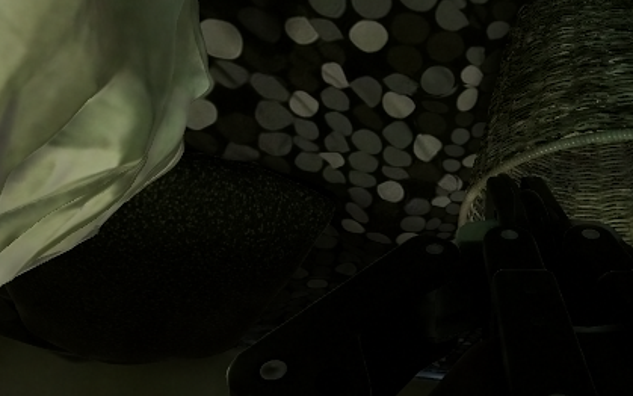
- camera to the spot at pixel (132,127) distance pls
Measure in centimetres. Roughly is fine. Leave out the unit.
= 25
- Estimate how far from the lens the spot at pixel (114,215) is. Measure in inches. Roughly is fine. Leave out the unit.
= 31
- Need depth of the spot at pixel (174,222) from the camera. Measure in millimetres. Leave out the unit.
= 805
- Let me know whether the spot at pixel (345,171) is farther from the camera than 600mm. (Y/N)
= Y.
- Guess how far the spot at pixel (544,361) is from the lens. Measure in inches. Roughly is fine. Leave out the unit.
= 3
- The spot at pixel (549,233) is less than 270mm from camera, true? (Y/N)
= Y.
